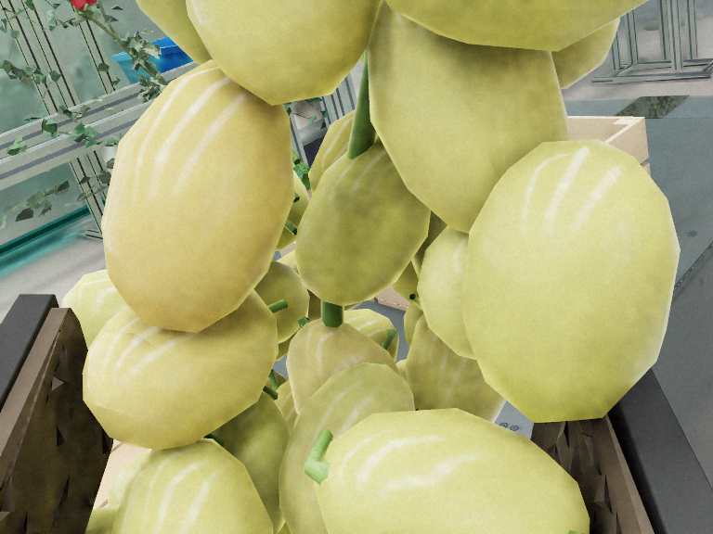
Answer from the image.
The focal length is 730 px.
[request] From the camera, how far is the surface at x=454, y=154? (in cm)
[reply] 6.3
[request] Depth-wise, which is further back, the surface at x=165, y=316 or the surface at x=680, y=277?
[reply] surface at x=680, y=277
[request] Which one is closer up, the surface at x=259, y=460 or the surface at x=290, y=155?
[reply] surface at x=290, y=155
